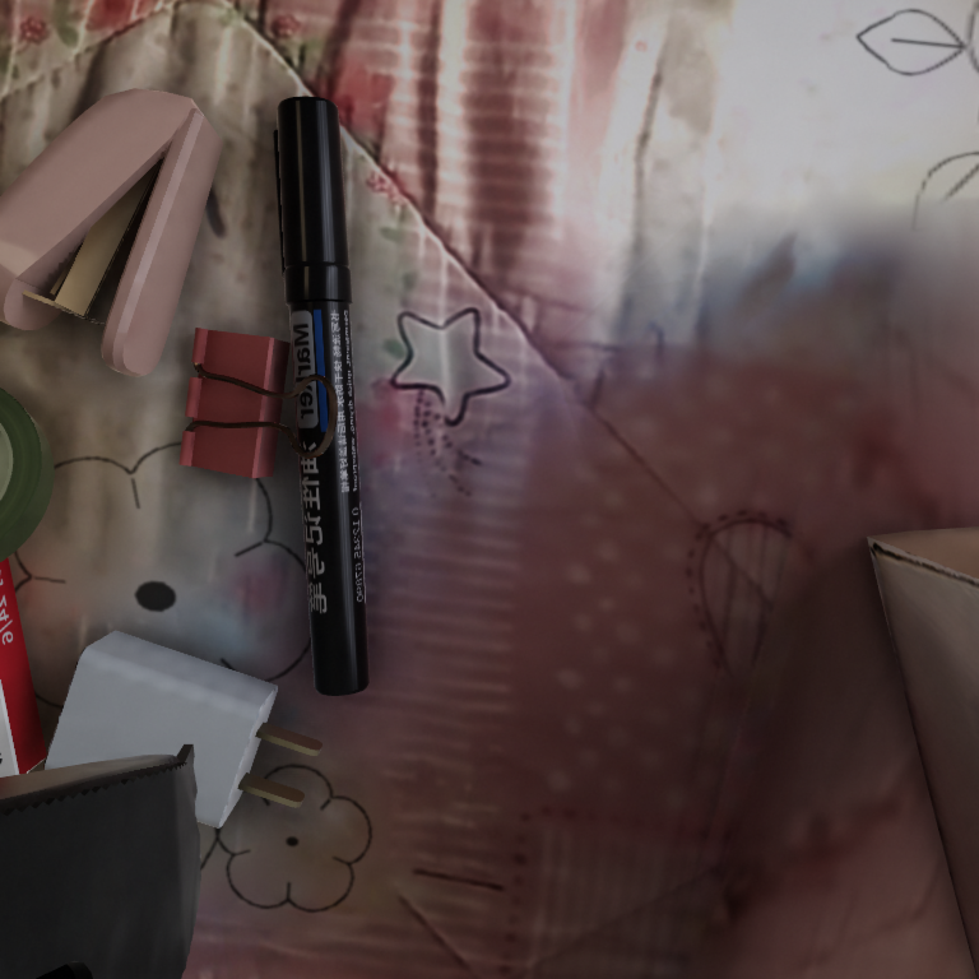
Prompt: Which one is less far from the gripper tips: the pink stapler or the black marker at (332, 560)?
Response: the black marker

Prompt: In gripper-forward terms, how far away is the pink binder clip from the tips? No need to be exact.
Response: about 13 centimetres

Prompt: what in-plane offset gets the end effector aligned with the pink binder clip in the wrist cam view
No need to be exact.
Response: left 7 centimetres, up 2 centimetres

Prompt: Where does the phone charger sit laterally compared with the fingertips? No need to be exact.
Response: left 9 centimetres

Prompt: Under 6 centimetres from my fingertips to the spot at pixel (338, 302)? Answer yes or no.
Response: no

